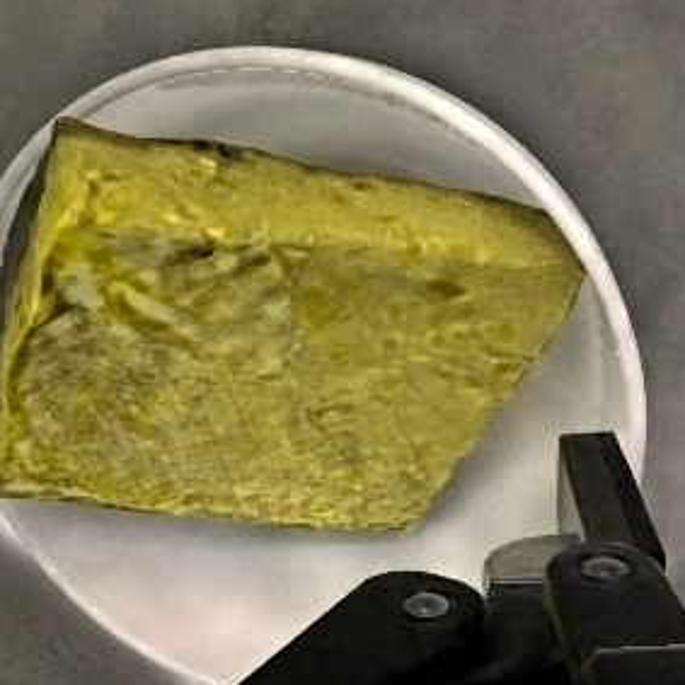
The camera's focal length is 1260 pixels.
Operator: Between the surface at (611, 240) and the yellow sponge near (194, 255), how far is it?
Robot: 89 mm.
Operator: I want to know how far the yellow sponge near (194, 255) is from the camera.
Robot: 179 mm.
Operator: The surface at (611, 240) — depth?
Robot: 234 mm.
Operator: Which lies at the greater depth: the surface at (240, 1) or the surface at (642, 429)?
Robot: The surface at (240, 1).
